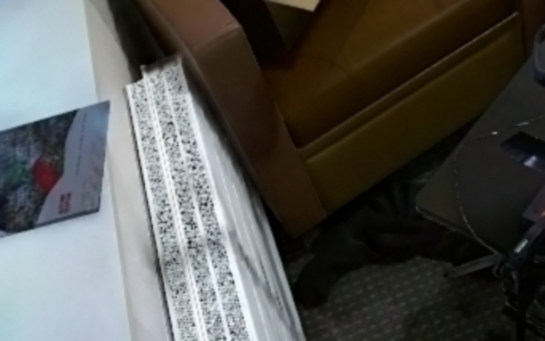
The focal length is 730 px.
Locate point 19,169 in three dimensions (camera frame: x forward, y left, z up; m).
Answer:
(1.119, 0.373, 0.000)

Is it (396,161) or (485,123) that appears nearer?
(485,123)

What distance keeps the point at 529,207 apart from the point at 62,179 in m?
0.65

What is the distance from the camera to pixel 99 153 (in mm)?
1086

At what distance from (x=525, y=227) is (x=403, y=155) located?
92.5cm

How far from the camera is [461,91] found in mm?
1704

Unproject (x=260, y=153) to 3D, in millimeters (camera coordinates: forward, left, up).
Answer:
(1530, 24, 34)

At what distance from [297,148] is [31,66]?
567 mm

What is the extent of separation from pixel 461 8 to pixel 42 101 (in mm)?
873

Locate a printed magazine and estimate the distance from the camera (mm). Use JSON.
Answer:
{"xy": [2, 169], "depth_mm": 1132}

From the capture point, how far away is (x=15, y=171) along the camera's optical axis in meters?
1.12

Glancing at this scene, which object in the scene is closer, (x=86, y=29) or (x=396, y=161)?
(x=86, y=29)

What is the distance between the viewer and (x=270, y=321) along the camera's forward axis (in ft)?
3.81

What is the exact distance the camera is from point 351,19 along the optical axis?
160.0 centimetres

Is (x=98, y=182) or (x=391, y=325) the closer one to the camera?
(x=98, y=182)

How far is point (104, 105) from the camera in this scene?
3.782 feet

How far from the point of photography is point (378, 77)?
155.2cm

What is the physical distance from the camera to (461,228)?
854 millimetres
